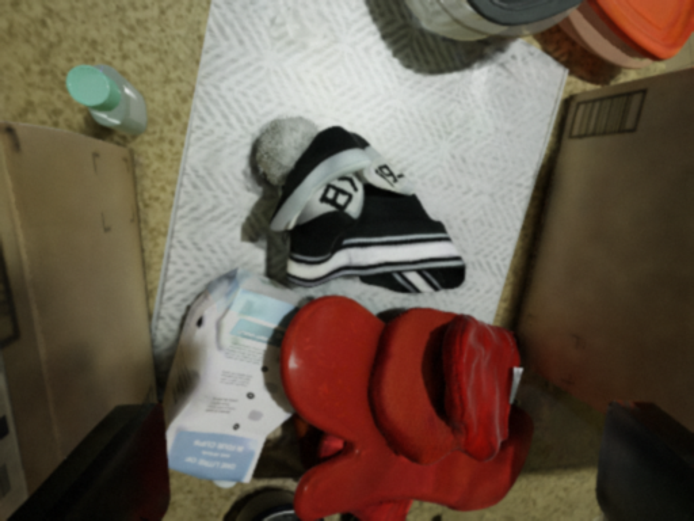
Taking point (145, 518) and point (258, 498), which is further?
point (258, 498)

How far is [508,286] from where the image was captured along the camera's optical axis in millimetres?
482

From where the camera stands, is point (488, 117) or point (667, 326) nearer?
point (667, 326)

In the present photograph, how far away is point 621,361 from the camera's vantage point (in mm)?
368

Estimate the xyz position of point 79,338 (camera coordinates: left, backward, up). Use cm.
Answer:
(14.5, -21.9, -4.2)

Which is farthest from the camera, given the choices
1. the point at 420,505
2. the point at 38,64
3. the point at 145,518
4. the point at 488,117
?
the point at 420,505

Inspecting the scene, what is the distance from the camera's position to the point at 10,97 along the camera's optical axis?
318mm

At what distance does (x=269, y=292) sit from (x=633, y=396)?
33.6 centimetres

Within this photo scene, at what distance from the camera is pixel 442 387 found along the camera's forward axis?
384 mm

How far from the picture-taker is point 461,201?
0.440 m

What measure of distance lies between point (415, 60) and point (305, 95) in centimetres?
11.6

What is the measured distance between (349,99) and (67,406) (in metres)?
0.325

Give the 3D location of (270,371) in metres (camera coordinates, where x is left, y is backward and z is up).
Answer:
(0.069, -0.366, -0.100)

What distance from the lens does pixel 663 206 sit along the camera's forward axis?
344 mm

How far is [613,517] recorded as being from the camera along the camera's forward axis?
0.070 meters

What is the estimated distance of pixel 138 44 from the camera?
0.334 metres

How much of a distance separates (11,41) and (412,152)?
1.138ft
